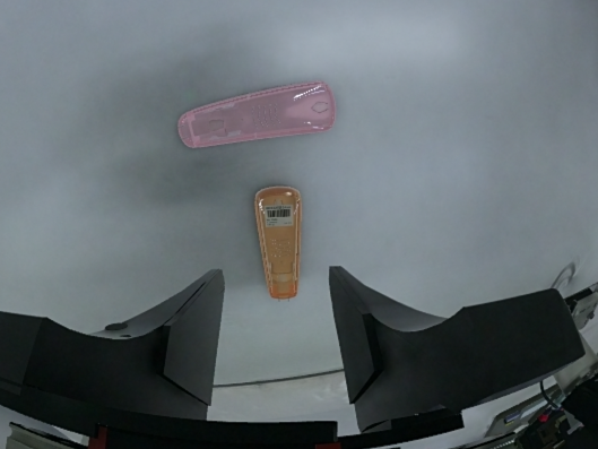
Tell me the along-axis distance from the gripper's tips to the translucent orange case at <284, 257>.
1.4 inches
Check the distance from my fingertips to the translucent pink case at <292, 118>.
3.0 inches
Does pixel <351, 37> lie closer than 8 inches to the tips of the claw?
yes
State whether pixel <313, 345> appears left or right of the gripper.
right
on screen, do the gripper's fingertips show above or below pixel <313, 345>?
above
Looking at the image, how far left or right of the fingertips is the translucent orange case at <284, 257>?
0.1 inches right
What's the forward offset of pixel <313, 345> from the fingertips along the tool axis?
0.5 inches
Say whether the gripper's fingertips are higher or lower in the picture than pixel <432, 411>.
higher
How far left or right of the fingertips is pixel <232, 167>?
1.1 inches left
